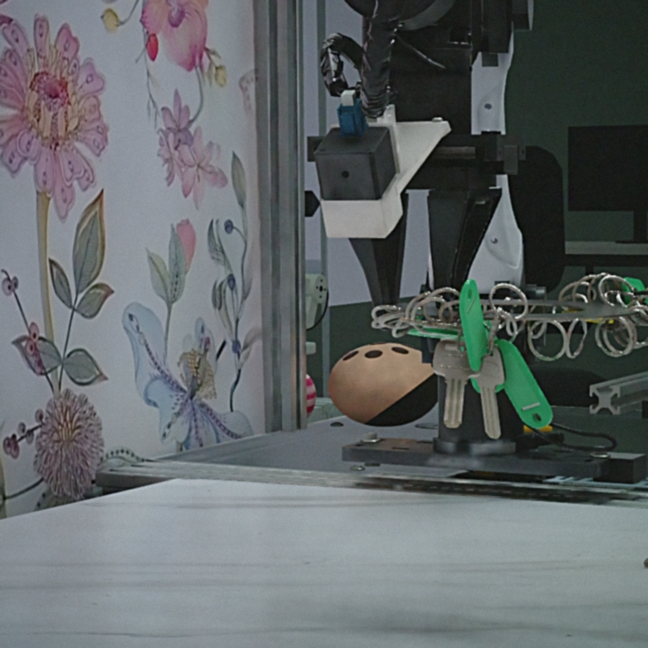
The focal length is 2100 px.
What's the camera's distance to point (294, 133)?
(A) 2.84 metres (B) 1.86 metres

(B) 1.86 metres

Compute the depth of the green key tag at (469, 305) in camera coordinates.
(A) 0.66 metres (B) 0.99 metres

(B) 0.99 metres

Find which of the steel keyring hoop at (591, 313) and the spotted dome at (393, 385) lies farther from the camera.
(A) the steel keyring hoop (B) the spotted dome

(B) the spotted dome

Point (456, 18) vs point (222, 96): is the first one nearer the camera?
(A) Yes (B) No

(A) Yes

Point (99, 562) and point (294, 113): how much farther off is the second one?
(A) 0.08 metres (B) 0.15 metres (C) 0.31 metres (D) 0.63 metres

(D) 0.63 metres

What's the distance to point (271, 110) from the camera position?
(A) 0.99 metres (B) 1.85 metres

(B) 1.85 metres

